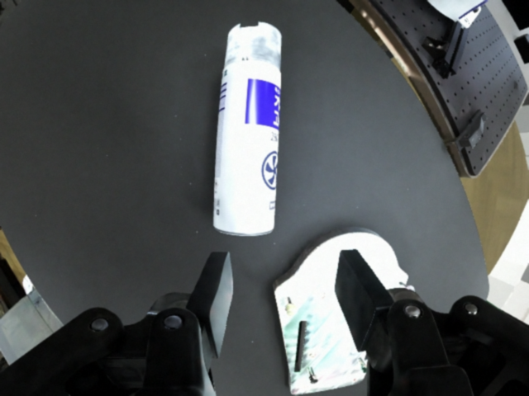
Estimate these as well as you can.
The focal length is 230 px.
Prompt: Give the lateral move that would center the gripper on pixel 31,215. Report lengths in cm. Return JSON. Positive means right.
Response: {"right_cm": -37.6}

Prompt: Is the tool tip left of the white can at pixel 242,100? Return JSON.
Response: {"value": false}

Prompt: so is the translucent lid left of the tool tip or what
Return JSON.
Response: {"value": true}

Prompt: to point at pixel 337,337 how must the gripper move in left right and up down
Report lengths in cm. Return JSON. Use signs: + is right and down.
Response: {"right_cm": 9.1, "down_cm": 19.5}

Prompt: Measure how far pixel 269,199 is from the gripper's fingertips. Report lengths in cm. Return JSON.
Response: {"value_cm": 11.8}

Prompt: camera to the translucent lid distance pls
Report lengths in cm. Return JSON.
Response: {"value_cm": 18.6}

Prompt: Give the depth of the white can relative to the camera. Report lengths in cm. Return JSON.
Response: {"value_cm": 18.9}

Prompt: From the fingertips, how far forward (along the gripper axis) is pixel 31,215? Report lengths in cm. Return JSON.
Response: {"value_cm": 13.5}

